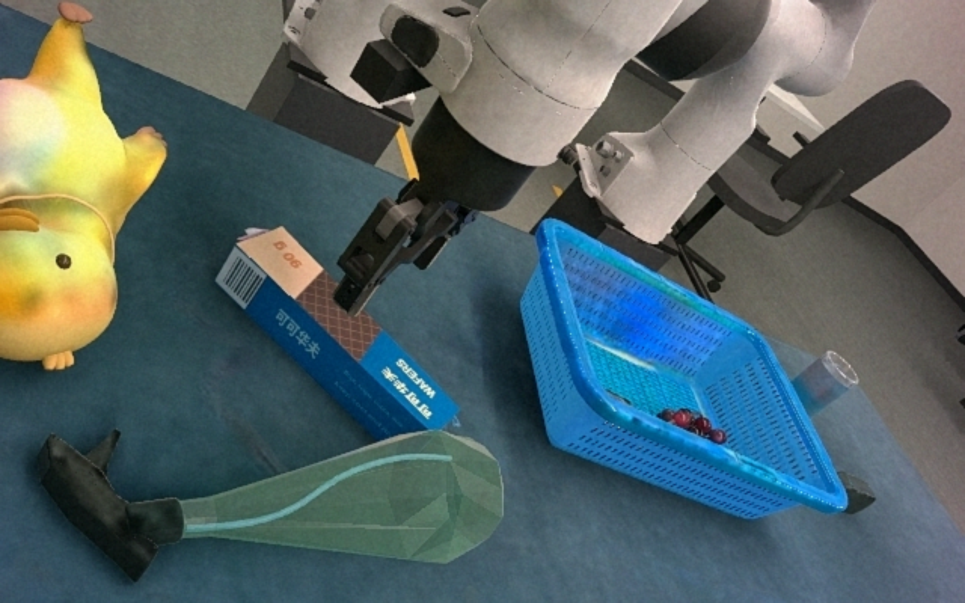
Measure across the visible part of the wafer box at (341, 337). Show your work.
Real span: about 6.5 cm
Edge pixels: (307, 372), (366, 313)
Span in the image = sqrt((366 - 307)^2 + (372 - 313)^2) = 83 px
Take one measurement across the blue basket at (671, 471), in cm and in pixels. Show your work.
Real span: about 36.7 cm
Edge pixels: (521, 313), (845, 491)
Span in the image = sqrt((845 - 521)^2 + (491 - 313)^2) = 370 px
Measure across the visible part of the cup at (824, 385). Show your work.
Real span: about 5.3 cm
Edge pixels: (809, 365), (835, 399)
Span in the image = sqrt((835 - 809)^2 + (399 - 365)^2) = 43 px
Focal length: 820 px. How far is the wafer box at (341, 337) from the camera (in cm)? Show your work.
Depth = focal length * real span / span in the image = 820 * 6.5 / 83 = 64.2 cm
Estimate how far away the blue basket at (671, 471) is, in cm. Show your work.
Depth = focal length * real span / span in the image = 820 * 36.7 / 370 = 81.3 cm
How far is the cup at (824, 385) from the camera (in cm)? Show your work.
Depth = focal length * real span / span in the image = 820 * 5.3 / 43 = 101.1 cm
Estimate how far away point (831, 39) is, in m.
1.101
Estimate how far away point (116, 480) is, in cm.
47.0
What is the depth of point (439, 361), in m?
0.734
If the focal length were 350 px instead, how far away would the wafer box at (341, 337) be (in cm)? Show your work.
Depth = focal length * real span / span in the image = 350 * 6.5 / 83 = 27.4 cm
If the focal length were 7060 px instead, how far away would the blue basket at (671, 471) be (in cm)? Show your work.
Depth = focal length * real span / span in the image = 7060 * 36.7 / 370 = 700.3 cm
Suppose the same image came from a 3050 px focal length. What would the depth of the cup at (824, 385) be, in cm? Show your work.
Depth = focal length * real span / span in the image = 3050 * 5.3 / 43 = 375.9 cm
